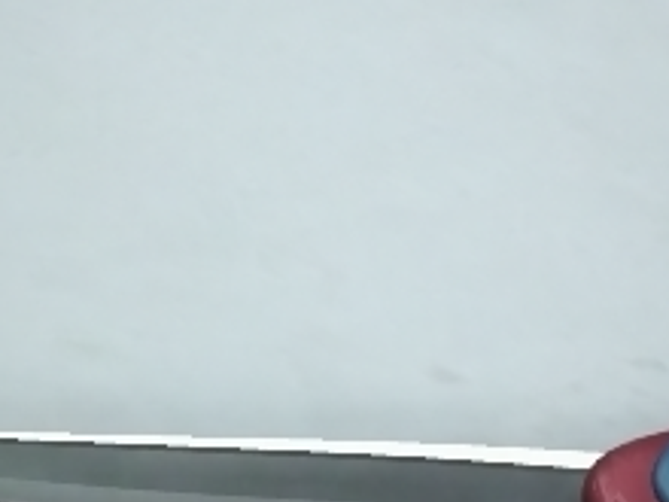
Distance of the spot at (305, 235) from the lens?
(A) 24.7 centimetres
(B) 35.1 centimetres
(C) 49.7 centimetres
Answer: C
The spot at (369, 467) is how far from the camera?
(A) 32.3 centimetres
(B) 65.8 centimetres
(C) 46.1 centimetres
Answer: C
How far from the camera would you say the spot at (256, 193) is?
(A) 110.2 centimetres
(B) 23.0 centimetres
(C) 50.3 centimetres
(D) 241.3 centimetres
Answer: C
